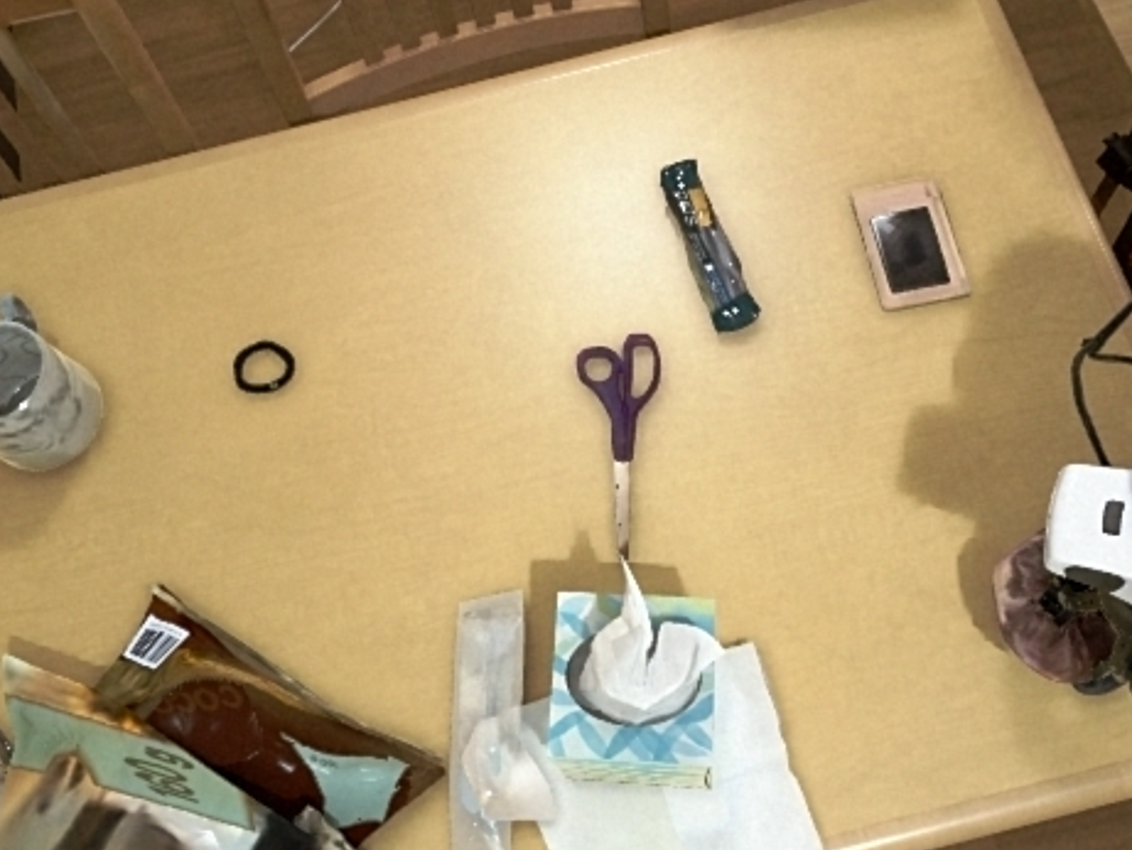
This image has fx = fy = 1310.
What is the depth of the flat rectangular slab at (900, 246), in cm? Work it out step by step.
True span ≈ 7.7 cm
Edge pixels: (867, 256), (952, 231)
Span in the image = √((952 − 867)² + (256 − 231)²) = 89 px
Distance from the camera = focal length × true span / span in the image = 1310 × 7.7 / 89 = 113.3 cm
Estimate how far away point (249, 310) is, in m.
1.176
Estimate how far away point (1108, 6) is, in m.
1.210
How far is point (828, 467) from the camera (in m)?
1.073
